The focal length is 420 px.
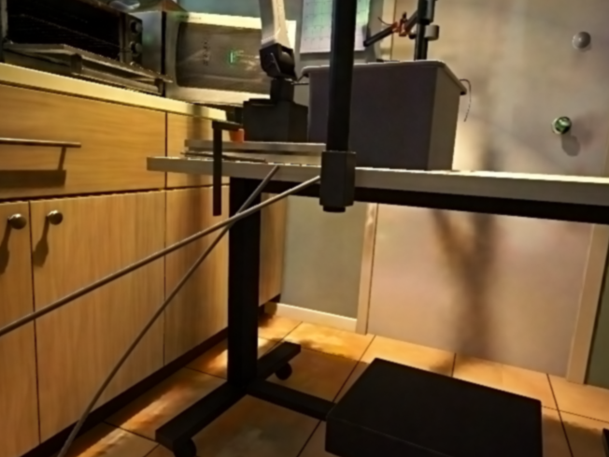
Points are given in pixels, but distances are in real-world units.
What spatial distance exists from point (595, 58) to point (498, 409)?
1.280 metres

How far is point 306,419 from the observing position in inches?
51.22

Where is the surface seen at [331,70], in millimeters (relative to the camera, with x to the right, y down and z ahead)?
(42, -246, 651)

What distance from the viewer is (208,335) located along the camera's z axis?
60.79 inches

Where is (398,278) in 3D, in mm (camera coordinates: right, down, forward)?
(420, 225, 1859)

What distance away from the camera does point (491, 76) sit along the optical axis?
1.600 meters

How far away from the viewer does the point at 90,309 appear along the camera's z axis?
3.449 feet

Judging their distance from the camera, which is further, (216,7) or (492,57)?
(216,7)

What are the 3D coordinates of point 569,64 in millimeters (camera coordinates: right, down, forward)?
(970, -602, 1491)

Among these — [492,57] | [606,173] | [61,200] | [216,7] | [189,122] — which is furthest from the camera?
[216,7]

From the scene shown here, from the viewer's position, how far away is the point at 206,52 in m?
1.404

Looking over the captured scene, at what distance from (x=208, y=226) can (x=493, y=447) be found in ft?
3.424

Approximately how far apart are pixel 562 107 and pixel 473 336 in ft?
3.203

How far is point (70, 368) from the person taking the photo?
1022 millimetres

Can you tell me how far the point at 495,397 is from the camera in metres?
1.055

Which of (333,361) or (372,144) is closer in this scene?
(372,144)

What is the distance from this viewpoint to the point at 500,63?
1.582 m

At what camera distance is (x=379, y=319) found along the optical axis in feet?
6.297

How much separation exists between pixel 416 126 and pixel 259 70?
0.795m

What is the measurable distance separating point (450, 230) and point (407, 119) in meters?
1.055

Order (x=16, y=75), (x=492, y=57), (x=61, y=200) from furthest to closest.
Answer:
(x=492, y=57)
(x=61, y=200)
(x=16, y=75)

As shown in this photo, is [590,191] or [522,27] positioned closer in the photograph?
[590,191]

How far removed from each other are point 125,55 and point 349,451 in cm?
126.3
